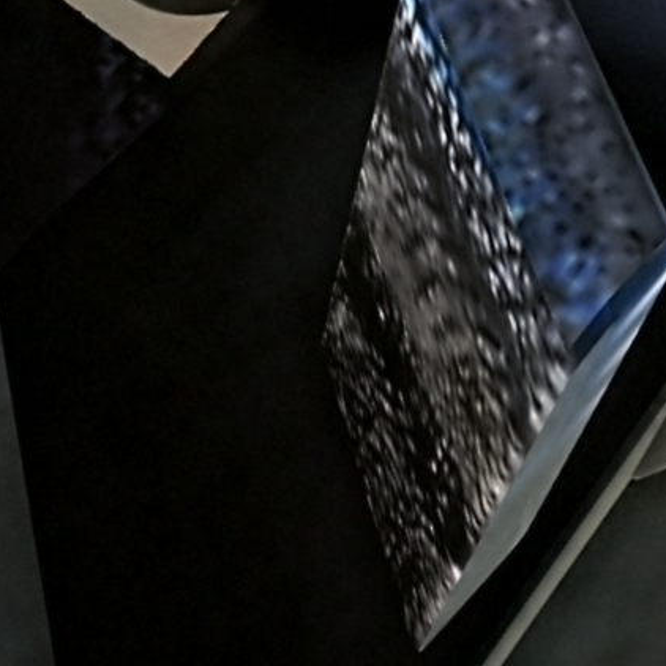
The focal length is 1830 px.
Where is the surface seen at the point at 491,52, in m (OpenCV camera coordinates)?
(0.008, -0.015, 0.095)

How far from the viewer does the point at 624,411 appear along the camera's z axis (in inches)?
6.10

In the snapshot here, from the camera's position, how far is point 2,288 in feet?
0.527

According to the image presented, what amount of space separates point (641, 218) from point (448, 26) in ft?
0.048

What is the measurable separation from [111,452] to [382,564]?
2.4 cm

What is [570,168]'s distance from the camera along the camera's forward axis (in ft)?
0.307

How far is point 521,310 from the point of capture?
0.096 meters

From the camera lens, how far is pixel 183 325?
15.9cm

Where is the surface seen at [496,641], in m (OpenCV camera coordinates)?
(0.013, 0.025, 0.152)

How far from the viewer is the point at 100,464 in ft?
0.508

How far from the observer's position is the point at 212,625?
0.493ft

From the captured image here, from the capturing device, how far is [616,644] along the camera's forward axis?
8.43 inches

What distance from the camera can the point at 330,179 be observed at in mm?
163

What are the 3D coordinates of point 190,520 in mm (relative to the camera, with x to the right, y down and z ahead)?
(-12, 15, 153)

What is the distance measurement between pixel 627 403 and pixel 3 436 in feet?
0.206
